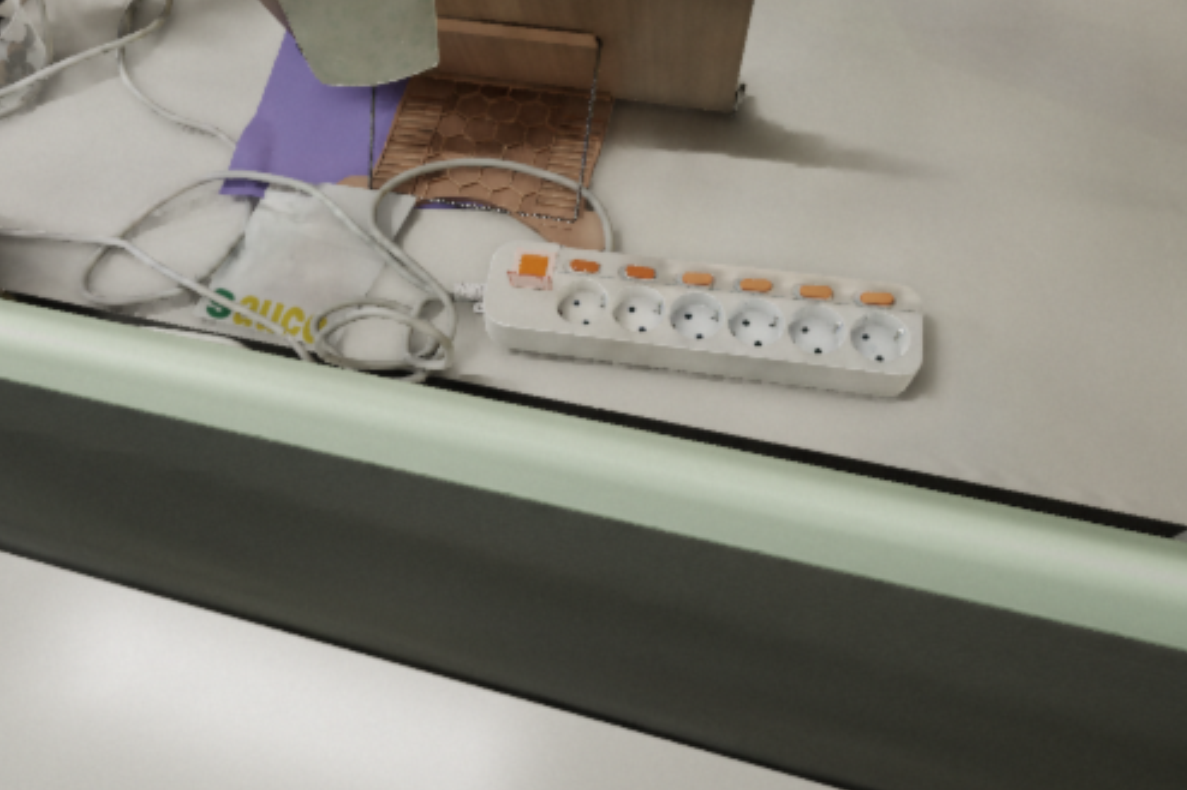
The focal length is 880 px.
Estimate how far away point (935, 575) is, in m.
0.202
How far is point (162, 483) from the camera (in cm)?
32.8
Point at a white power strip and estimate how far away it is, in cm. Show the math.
Position in the image: (866, 327)
Opposite edges: (454, 289), (922, 343)
Apparent size = √((922 − 454)² + (343 − 289)²) = 471 px
Real size ≈ 34.0 cm
Distance = focal length × real size / apparent size = 880 × 34.0 / 471 = 63.5 cm
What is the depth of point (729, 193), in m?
0.734
